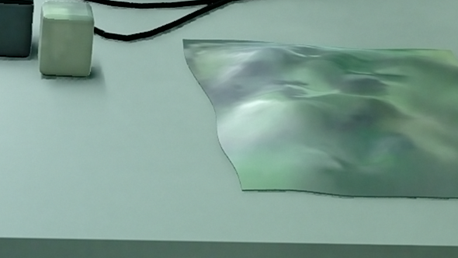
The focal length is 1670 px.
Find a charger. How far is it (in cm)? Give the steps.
Position in the image: (77, 26)
Opposite edges: (63, 76), (68, 1)
Apparent size = √((68 - 63)² + (76 - 1)²) = 75 px
True size ≈ 6.0 cm
Distance = focal length · true size / apparent size = 1670 · 6.0 / 75 = 133.6 cm
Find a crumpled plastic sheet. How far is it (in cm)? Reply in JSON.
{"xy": [322, 99], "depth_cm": 122.3}
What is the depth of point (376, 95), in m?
1.251
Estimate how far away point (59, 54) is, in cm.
124.8
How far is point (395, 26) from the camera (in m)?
1.485
